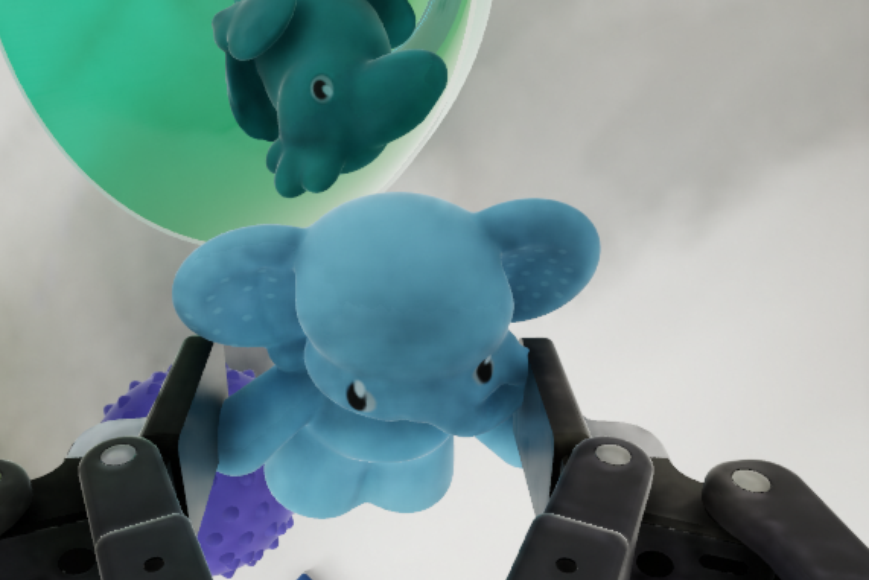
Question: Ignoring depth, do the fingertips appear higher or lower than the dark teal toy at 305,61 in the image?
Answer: In the image, the fingertips appear lower than the dark teal toy at 305,61.

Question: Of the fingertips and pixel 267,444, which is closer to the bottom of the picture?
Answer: Pixel 267,444 is closer to the bottom edge than the fingertips.

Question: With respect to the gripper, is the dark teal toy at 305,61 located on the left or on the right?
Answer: That's left.

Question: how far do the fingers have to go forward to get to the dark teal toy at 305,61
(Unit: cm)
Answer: 7.9 centimetres along the approach axis.

